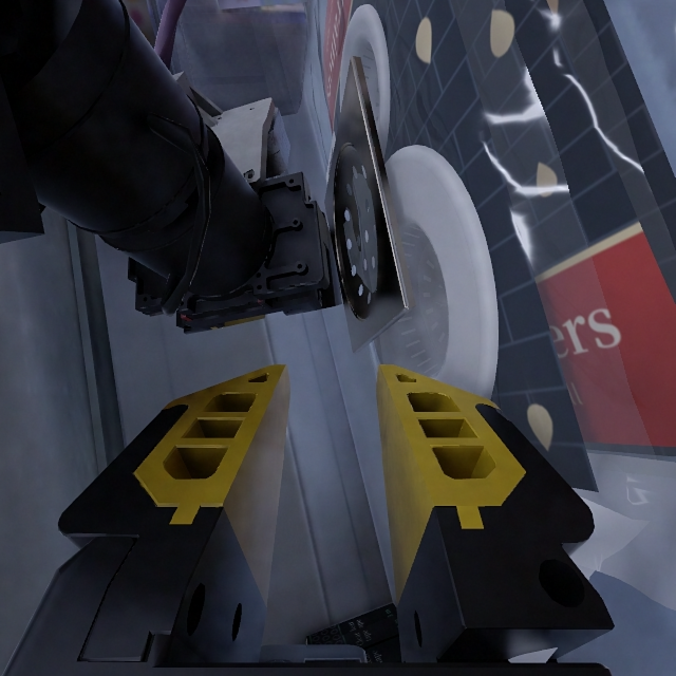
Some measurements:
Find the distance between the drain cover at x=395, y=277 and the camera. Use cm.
12.5 centimetres from the camera.
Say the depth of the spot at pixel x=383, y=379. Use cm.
Around 10.9 centimetres.
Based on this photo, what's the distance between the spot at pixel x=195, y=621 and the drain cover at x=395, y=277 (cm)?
That's roughly 10.3 centimetres.
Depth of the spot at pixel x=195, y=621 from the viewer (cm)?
Estimated at 5.2 centimetres.
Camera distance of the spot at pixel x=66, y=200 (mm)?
Somewhere near 102 millimetres.
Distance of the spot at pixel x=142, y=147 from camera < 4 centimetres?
no
